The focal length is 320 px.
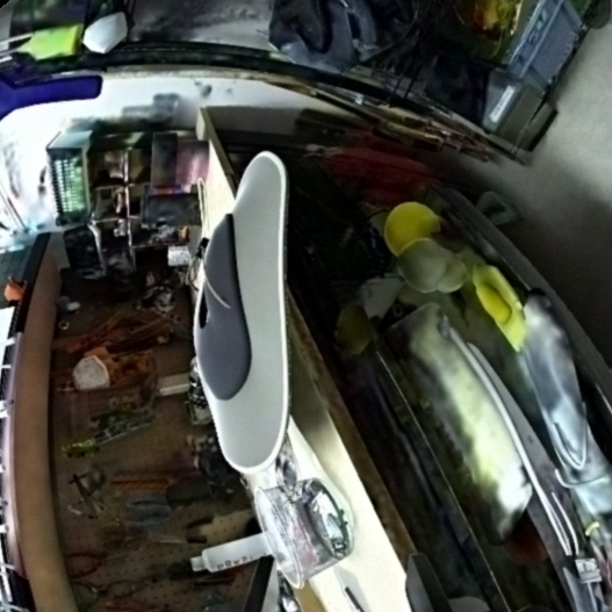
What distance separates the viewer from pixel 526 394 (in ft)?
0.948

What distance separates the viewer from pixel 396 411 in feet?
0.983

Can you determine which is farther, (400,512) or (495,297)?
(495,297)

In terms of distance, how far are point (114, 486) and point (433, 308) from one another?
78.3cm

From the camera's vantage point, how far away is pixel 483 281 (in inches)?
11.29

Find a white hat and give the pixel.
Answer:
(257,353)

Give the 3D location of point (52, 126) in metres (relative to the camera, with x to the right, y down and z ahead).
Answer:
(-0.780, -0.580, 0.681)

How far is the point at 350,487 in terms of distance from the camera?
0.819 feet

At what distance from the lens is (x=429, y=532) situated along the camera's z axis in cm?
22.0

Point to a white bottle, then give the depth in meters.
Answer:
[231, 559], 0.483 meters

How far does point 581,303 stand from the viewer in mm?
718

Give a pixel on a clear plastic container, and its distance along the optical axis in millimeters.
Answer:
(306, 537), 227 millimeters

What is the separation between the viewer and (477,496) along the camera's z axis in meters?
0.238

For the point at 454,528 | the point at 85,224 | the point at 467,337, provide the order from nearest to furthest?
the point at 454,528, the point at 467,337, the point at 85,224

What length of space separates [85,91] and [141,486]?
2.592 ft

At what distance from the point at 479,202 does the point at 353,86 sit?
0.741 m

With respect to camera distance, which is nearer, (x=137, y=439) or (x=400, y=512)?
(x=400, y=512)

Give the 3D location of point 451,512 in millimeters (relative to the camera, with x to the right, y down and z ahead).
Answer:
(132, 186, 230)

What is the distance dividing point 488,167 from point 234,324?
1.135 m

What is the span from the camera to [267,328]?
23.1 centimetres
